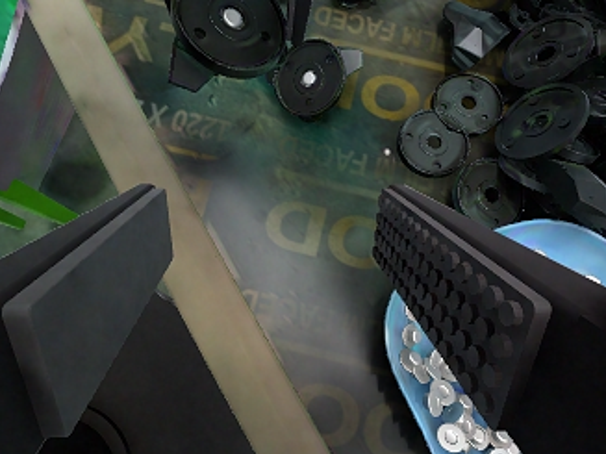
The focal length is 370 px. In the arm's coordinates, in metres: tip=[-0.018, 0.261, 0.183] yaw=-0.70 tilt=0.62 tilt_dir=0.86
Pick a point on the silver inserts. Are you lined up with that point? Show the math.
Silver inserts: pixel (456, 432)
Going straight down, the gripper lands at: (268, 280)
Offset right in the image ≈ 0.090 m
Offset up in the image ≈ -0.079 m
Image right, in the arm's axes = (cos(yaw), sin(yaw)) = (cos(-0.70), sin(-0.70)) = (0.765, -0.644)
Image up, in the arm's axes = (-sin(yaw), cos(yaw)) = (0.644, 0.765)
Move = offset right × image right + offset up × image up = 0.090 × (0.765, -0.644) + (-0.079) × (0.644, 0.765) = (0.018, -0.118) m
New position = tip + move = (-0.018, 0.261) + (0.018, -0.118) = (0.000, 0.143) m
Distance to move = √(0.018² + (-0.118)²) = 0.119 m
Lined up (within 0.02 m)? 0.119 ≥ 0.02, so no
